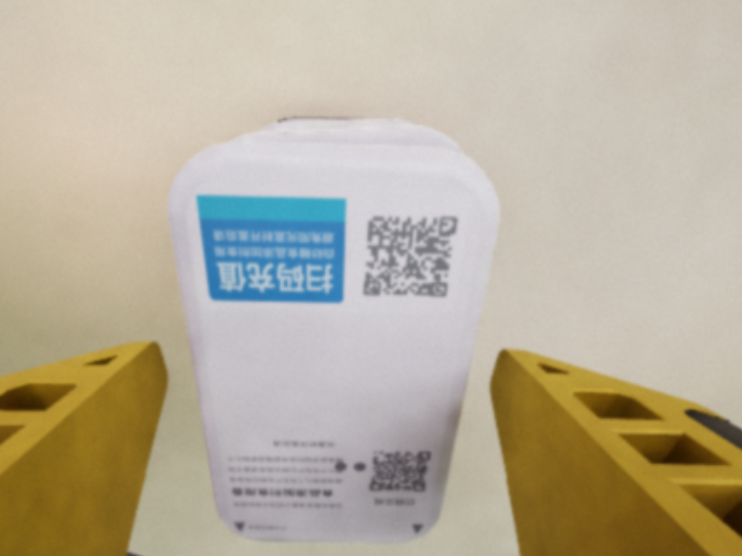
Give me the width of the white rounded slab at [269, 265], please. Answer: 5.7 centimeters
